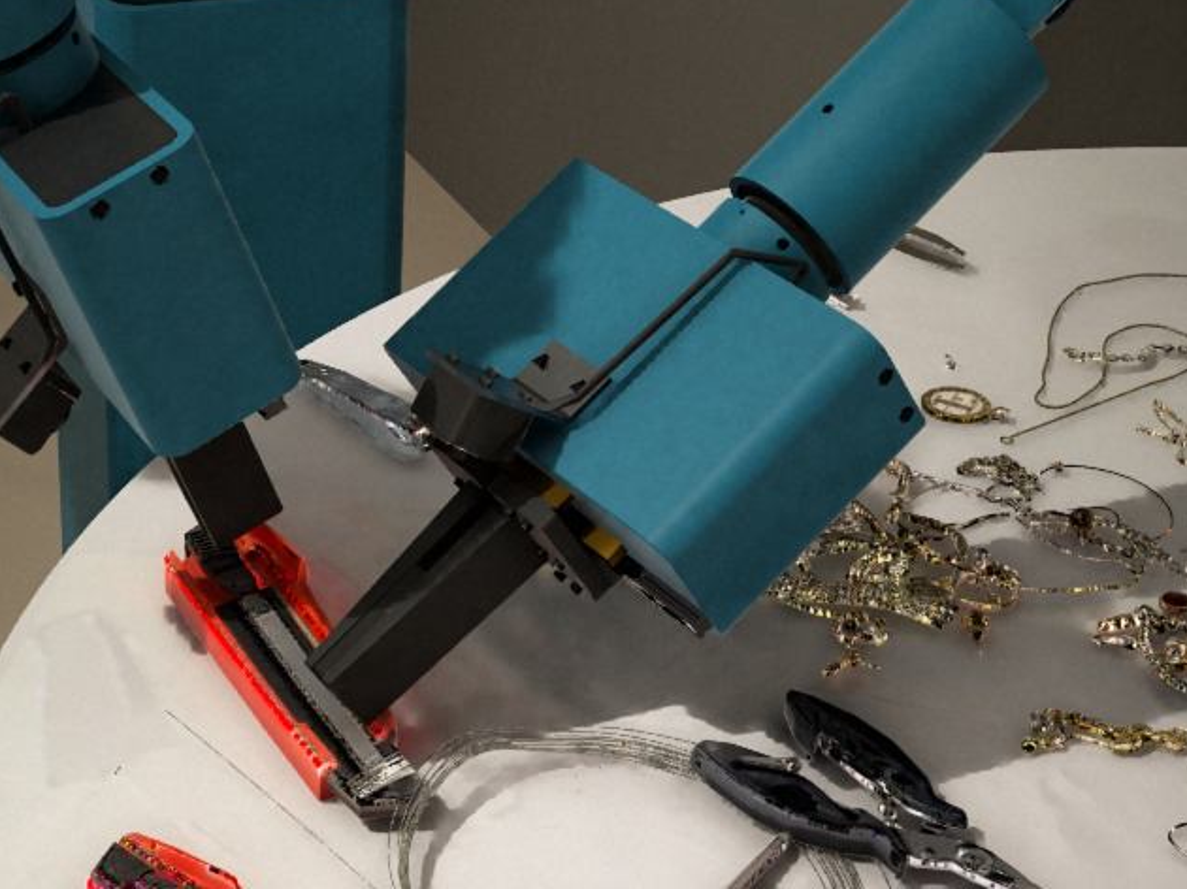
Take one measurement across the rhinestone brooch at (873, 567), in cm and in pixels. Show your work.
True span ≈ 2.0 cm
Opposite edges: (850, 570), (913, 563)
Span in the image = sqrt((913 - 850)^2 + (570 - 563)^2) = 63 px
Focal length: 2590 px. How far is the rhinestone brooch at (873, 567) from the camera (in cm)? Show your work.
Depth = focal length * true span / span in the image = 2590 * 2.0 / 63 = 82.2 cm
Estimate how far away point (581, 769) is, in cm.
73.8
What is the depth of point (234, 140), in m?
1.14
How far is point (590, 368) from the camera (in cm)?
72.5
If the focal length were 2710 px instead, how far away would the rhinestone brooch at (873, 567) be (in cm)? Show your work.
Depth = focal length * true span / span in the image = 2710 * 2.0 / 63 = 86.0 cm
